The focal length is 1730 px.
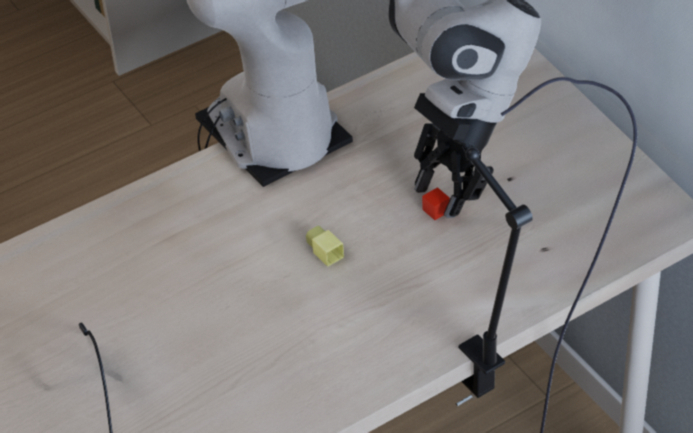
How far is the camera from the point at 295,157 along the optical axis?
270.3 centimetres

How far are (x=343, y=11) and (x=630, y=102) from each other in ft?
3.117

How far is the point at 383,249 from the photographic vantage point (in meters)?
2.594

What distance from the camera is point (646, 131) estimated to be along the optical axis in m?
2.753

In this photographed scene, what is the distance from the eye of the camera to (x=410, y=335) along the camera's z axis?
2472 mm

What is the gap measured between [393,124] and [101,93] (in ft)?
4.565

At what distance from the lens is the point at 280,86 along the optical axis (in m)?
2.610

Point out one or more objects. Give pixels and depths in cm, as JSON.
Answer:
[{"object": "red cube", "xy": [435, 207], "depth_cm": 261.2}, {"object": "yellow-green hollow block", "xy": [332, 244], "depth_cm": 256.3}]

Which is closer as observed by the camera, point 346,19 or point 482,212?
point 482,212

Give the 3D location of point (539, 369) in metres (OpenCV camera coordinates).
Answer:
(0.374, 0.297, 3.365)

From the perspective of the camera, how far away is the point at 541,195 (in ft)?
8.723

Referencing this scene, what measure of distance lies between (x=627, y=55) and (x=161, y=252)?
2.573 feet

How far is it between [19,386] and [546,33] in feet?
3.485

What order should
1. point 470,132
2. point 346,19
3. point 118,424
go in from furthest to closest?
1. point 346,19
2. point 470,132
3. point 118,424

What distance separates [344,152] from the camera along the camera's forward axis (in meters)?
2.750

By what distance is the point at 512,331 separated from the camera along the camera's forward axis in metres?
2.467

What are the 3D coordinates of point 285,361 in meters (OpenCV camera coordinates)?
(-0.086, 0.204, 2.449)

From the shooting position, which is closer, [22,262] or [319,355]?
[319,355]
